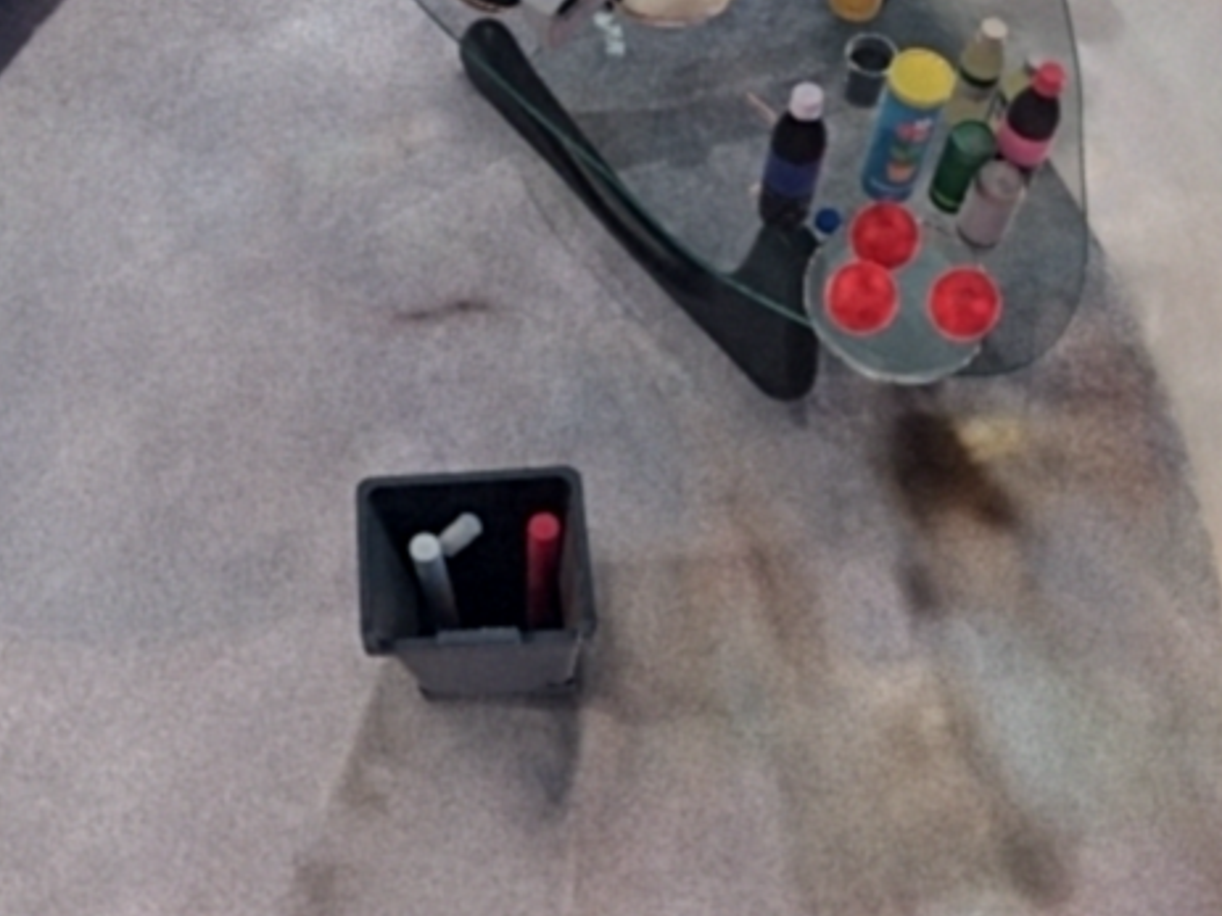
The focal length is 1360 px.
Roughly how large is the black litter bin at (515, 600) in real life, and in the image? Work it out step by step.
True size ~ 23.9 cm
Opposite edges: (359, 591), (591, 577)
Size in the image = sqrt((591 - 359)**2 + (591 - 577)**2) = 232 px
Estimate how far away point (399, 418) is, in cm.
178.4
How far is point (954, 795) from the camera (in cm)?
158.5
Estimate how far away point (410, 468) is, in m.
1.75
